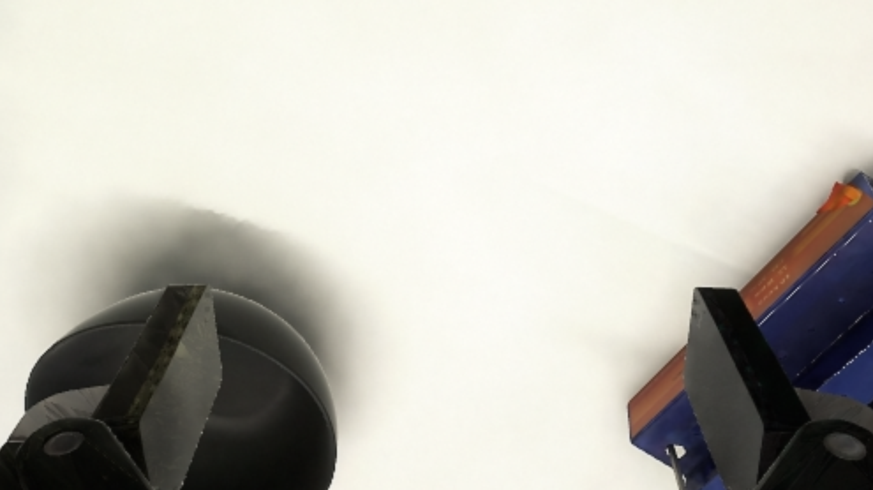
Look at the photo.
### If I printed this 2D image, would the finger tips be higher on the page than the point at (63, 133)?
no

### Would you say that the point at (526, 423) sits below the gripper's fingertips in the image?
yes

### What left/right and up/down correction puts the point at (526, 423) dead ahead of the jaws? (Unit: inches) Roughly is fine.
2 inches to the right and 11 inches down

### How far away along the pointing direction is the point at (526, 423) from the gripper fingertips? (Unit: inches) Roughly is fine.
11 inches

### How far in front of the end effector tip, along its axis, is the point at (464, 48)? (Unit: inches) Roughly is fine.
11 inches

